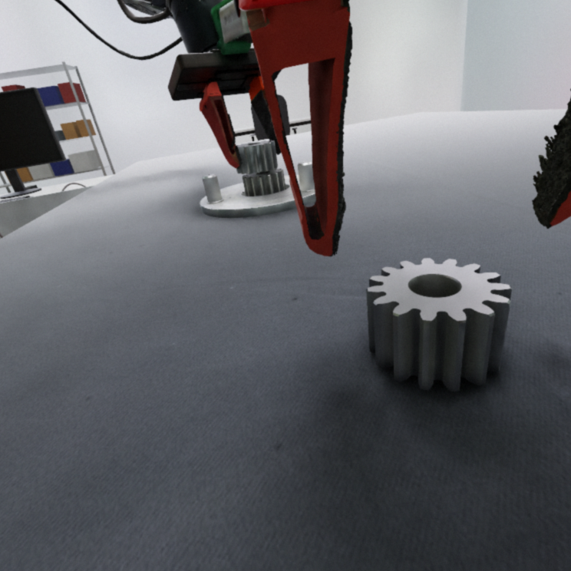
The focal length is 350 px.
range to the surface at x=536, y=260 (mm)	167
farther target (the surface at x=222, y=51, the surface at x=361, y=311)	surface at x=222, y=51
the steel planetary gear at x=262, y=158 to the surface at x=434, y=339 dist (mm)	281
greater camera distance (the surface at x=505, y=388, the steel planetary gear at x=262, y=158)	steel planetary gear at x=262, y=158
true distance the surface at x=215, y=534 to the silver carrier plate at x=222, y=208 (mm)	276
closer: the silver carrier plate at x=222, y=208 or the surface at x=434, y=339	surface at x=434, y=339
range to the surface at x=215, y=534 (mm)	80
the surface at x=37, y=527 distance to camera (mm)	87
